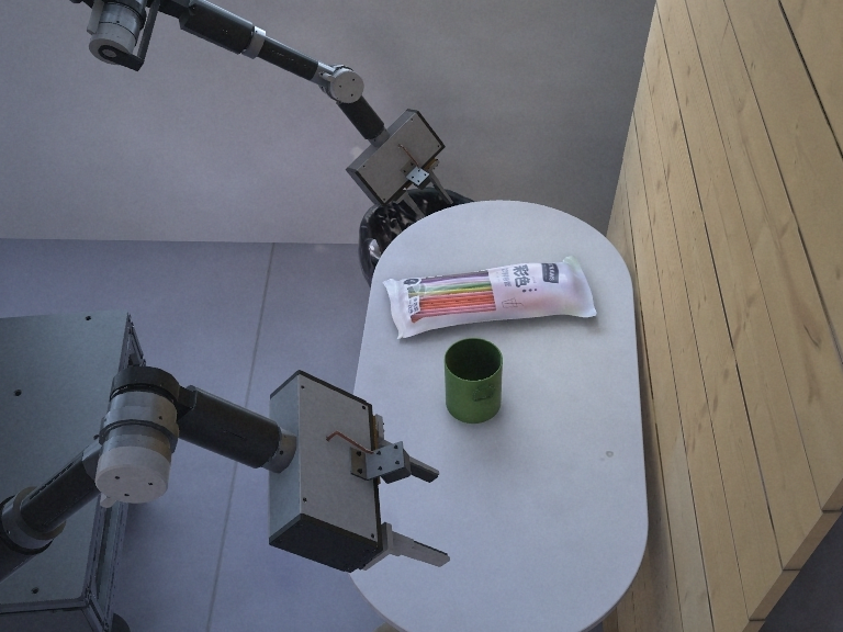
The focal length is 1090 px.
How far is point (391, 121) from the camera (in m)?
2.10
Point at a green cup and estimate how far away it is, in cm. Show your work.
Pixel: (478, 356)
Edge pixels: (473, 337), (473, 423)
Size in pixels = 423 - 337 = 86 px
Real size ~ 11.5 cm
Distance from the camera = focal length * real size / size in pixels = 1090 * 11.5 / 86 = 145.8 cm
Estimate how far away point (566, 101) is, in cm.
203.7
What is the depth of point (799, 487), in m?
0.96
